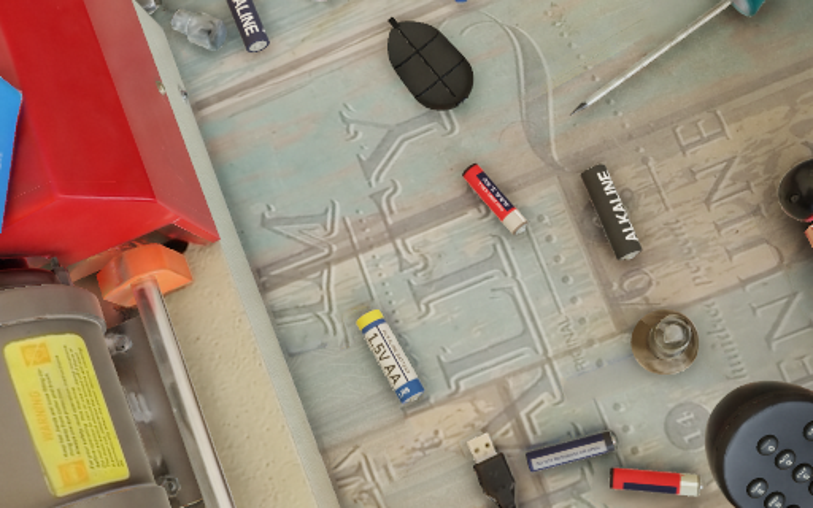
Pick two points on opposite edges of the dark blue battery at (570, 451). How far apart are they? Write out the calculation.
Real size ≈ 4.4 cm
Endpoints: (527, 463), (614, 439)
Size in the image = √((614 - 527)² + (463 - 439)²) = 90 px
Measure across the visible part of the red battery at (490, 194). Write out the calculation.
Real size ≈ 4.5 cm
Endpoints: (466, 167), (523, 231)
Size in the image = √((523 - 466)² + (231 - 167)²) = 86 px
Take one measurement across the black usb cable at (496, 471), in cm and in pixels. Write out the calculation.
Real size ≈ 1.7 cm
Endpoints: (478, 479), (509, 466)
Size in the image = √((509 - 478)² + (479 - 466)²) = 34 px
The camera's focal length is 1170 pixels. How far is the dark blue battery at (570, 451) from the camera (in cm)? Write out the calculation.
Depth = focal length × real size / size in the image = 1170 × 4.4 / 90 = 57.2 cm
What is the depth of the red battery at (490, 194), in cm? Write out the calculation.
Depth = focal length × real size / size in the image = 1170 × 4.5 / 86 = 61.2 cm
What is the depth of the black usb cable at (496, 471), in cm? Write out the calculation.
Depth = focal length × real size / size in the image = 1170 × 1.7 / 34 = 58.5 cm
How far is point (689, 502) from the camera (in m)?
0.57
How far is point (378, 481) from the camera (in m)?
0.60
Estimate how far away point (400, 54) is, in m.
0.64
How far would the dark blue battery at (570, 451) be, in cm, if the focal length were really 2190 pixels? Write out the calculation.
Depth = focal length × real size / size in the image = 2190 × 4.4 / 90 = 107.1 cm
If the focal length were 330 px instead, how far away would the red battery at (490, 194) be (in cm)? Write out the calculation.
Depth = focal length × real size / size in the image = 330 × 4.5 / 86 = 17.3 cm
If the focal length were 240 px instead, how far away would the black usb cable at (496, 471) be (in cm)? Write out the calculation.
Depth = focal length × real size / size in the image = 240 × 1.7 / 34 = 12.0 cm
